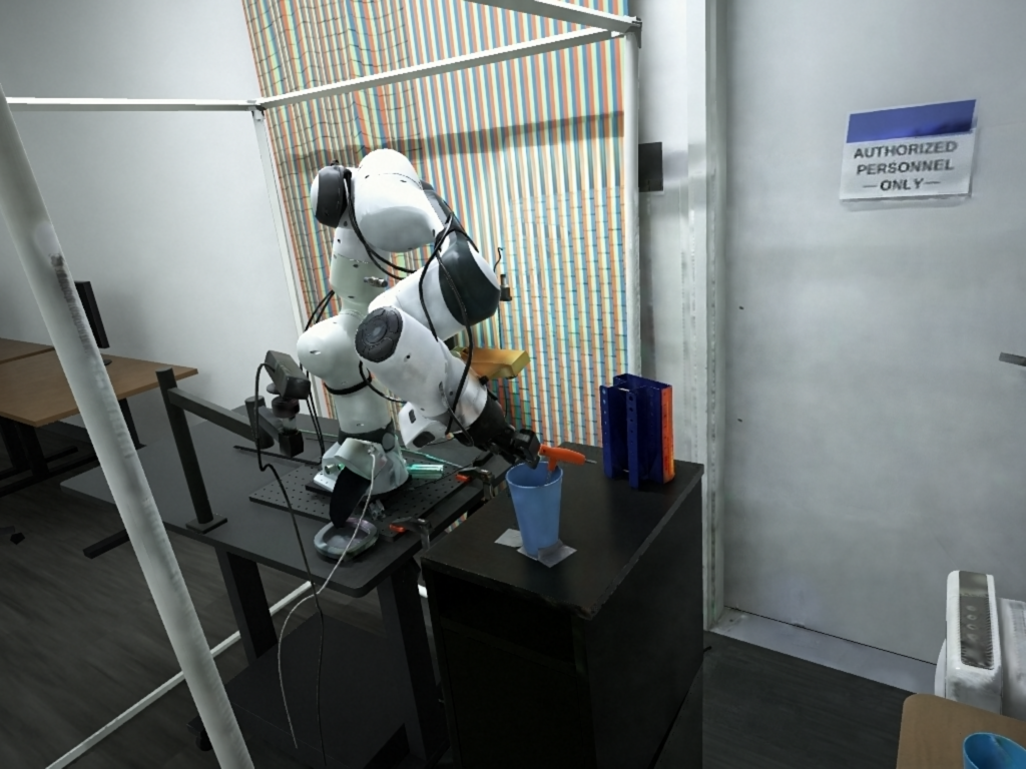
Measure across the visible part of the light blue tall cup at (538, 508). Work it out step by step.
Physical span ≈ 7.1 cm
Edge pixels: (515, 508), (560, 508)
Apparent span = 560 - 515 = 45 px
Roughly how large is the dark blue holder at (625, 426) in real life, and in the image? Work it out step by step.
Physical span ≈ 21.4 cm
Edge pixels: (635, 375), (639, 486)
Apparent span = sqrt((639 - 635)^2 + (486 - 375)^2) = 111 px
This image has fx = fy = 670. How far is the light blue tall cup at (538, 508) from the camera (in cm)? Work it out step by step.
Depth = focal length * physical span / apparent span = 670 * 7.1 / 45 = 105.7 cm
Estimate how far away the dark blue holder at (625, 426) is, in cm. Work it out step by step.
Depth = focal length * physical span / apparent span = 670 * 21.4 / 111 = 129.2 cm
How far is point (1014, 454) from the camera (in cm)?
171.9
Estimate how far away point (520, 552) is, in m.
1.09
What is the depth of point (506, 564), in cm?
106.4
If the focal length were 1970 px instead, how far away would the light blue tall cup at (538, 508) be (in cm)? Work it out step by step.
Depth = focal length * physical span / apparent span = 1970 * 7.1 / 45 = 310.8 cm
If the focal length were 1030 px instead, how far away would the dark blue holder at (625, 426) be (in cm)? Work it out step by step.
Depth = focal length * physical span / apparent span = 1030 * 21.4 / 111 = 198.6 cm
